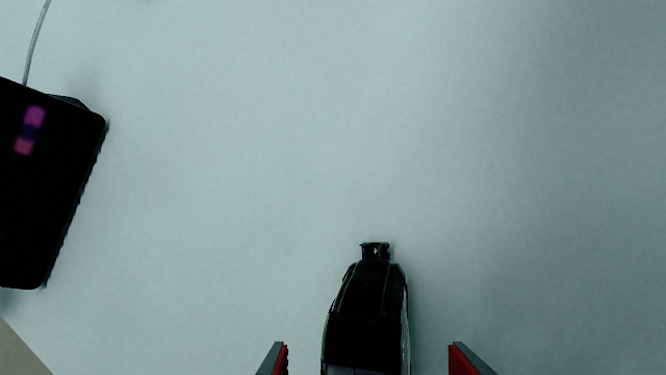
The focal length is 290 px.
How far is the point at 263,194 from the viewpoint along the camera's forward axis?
10.24 inches

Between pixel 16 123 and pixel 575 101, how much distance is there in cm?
49.7

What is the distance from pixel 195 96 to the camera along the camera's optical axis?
29.4cm

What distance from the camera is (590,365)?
177 mm

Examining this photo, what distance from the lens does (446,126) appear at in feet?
0.698

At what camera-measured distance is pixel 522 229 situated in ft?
0.634

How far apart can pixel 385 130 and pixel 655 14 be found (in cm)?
17.6

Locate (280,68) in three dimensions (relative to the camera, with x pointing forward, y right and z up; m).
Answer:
(0.263, -0.048, 0.109)

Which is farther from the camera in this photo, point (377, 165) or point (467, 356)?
point (377, 165)

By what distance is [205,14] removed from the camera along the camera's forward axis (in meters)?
0.296

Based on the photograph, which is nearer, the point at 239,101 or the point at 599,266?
the point at 599,266

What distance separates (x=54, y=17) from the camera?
0.381 metres

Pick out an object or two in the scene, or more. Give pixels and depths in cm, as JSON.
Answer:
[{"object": "charging cable", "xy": [45, 6], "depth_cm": 30.1}, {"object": "black tape measure", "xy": [352, 345], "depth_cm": 14.6}]

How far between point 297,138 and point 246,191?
6.9 centimetres

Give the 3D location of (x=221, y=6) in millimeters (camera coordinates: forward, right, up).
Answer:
(290, -113, 182)

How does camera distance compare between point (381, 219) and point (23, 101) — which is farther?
point (23, 101)

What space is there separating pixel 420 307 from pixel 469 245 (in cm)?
5.8

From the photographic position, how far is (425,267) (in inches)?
8.34
